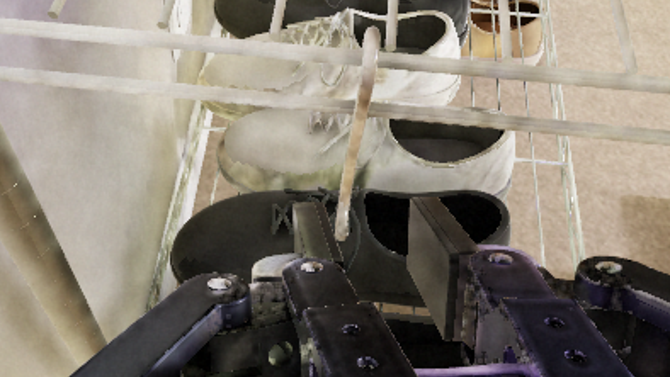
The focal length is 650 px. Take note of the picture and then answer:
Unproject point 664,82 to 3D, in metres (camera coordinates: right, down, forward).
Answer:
(0.080, -0.026, 0.172)

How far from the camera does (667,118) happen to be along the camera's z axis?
3.219 feet

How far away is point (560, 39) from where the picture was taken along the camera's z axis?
106.2 cm

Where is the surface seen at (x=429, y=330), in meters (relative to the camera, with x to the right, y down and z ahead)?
(0.074, 0.114, 0.532)

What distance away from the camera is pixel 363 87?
0.168 meters

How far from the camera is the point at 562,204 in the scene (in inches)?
34.50

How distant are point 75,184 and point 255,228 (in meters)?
0.166

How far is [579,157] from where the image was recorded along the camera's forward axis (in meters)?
0.926

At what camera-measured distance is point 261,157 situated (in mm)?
625

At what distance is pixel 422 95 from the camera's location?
722 mm

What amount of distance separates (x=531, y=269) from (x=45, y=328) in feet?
1.154

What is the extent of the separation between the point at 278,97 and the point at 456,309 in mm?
78

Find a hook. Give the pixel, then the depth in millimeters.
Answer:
(369,61), 163 millimeters

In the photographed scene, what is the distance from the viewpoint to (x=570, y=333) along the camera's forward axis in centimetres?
10.2

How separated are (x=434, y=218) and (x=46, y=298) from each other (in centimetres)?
23.3
